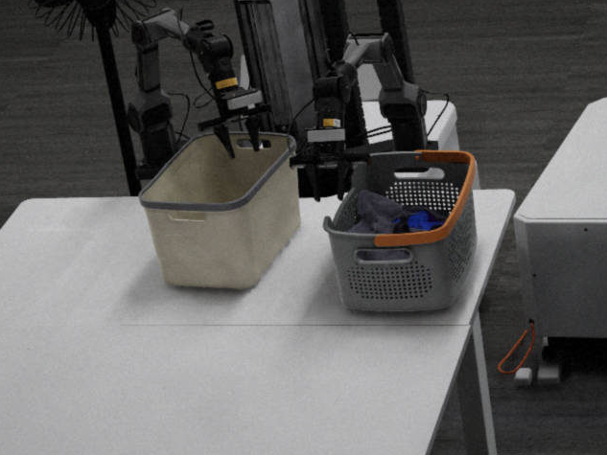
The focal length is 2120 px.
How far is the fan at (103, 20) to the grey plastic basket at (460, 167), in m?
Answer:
1.56 m
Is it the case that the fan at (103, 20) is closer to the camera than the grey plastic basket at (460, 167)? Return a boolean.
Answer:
False
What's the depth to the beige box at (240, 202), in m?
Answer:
4.40 m
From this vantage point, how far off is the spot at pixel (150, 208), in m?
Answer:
4.46 m
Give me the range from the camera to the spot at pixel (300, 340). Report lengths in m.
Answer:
4.27 m
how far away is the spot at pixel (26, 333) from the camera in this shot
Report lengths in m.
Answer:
4.47 m
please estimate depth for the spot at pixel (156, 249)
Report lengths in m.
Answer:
4.53 m
